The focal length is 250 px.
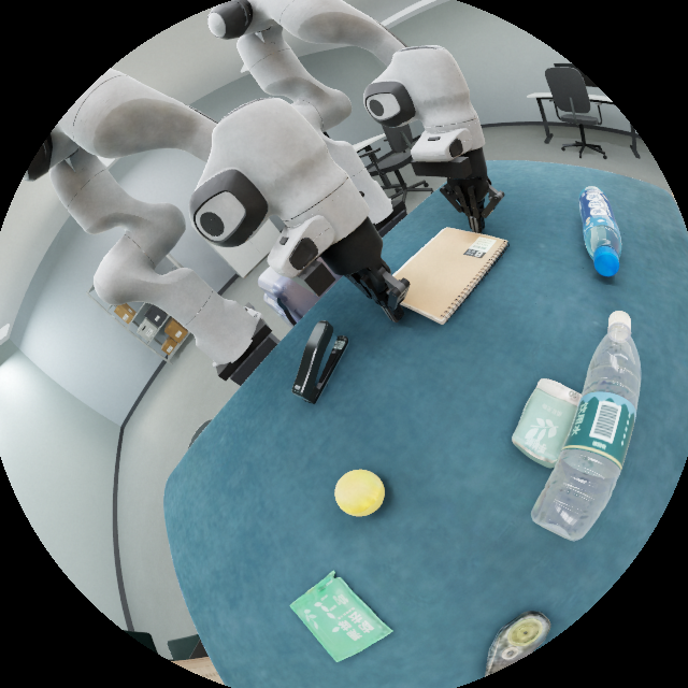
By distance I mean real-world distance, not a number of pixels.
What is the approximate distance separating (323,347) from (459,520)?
11.21 inches

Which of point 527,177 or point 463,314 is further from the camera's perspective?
point 527,177

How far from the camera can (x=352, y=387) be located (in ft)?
1.147

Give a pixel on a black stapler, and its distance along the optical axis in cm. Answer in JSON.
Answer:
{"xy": [325, 361], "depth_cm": 38.0}

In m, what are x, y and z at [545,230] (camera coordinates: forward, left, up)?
(0.315, -0.367, 0.206)

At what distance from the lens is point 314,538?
0.771ft

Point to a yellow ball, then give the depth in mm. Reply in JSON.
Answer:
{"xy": [356, 501], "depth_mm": 202}

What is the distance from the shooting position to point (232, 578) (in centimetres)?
22.9

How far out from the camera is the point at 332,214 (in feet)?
0.716

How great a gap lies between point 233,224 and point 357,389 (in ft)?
0.852

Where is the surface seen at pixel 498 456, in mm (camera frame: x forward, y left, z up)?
(198, -154, -112)

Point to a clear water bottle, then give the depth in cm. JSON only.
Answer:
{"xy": [589, 435], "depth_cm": 11.5}

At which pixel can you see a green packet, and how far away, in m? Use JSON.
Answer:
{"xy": [339, 614], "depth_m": 0.152}

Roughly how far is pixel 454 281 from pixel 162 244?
0.550 meters

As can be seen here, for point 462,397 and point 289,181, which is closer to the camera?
point 289,181

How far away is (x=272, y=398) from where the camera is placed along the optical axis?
1.393ft

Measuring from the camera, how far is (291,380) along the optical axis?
1.400ft

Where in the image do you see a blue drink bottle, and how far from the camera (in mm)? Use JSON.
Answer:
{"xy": [597, 232], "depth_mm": 190}

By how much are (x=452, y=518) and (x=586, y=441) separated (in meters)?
0.142

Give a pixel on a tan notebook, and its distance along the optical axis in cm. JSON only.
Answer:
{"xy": [466, 264], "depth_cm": 36.0}

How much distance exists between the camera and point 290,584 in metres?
0.201

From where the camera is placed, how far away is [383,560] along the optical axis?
7.33 inches

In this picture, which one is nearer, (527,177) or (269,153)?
(269,153)
